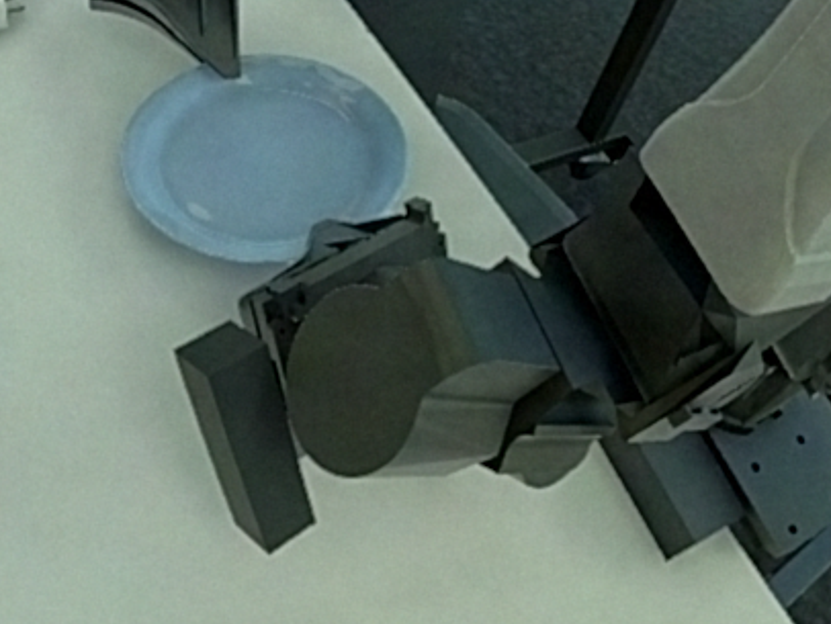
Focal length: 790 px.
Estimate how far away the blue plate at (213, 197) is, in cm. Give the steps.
Physical span ≈ 17.4 cm
Edge pixels: (120, 157), (409, 157)
Span in pixels = 409 - 120 = 289 px
Depth = focal length * physical span / span in pixels = 790 * 17.4 / 289 = 47.6 cm
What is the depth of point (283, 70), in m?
0.51
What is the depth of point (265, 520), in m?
0.28
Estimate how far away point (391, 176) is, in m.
0.47
